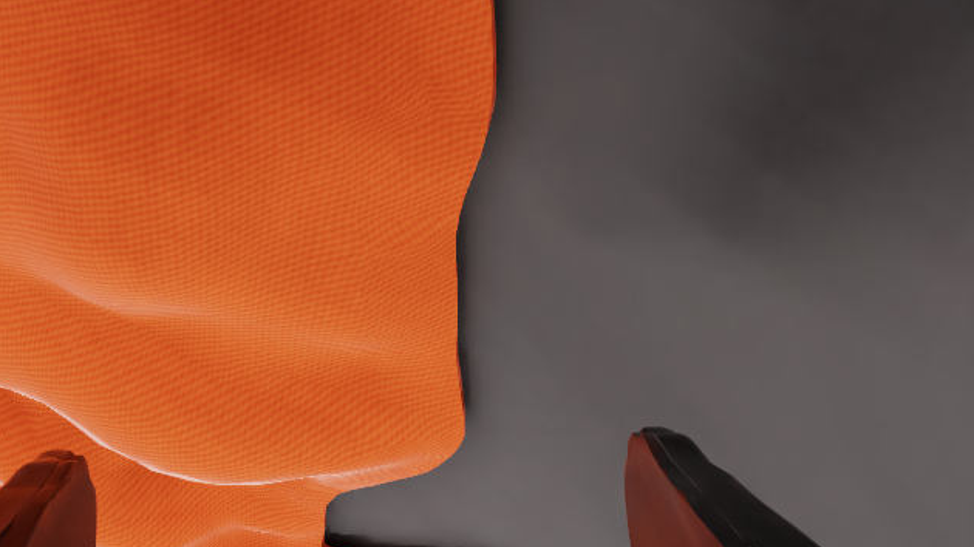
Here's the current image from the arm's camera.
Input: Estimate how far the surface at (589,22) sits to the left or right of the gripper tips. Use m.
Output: 0.026 meters right to line up with the surface at (589,22).
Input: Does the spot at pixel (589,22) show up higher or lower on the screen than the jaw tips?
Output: The spot at pixel (589,22) is higher in the picture.
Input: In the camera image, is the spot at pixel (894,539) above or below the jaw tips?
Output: In the camera image, the spot at pixel (894,539) is below the jaw tips.
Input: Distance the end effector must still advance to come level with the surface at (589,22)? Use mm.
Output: The surface at (589,22): 34 millimeters.
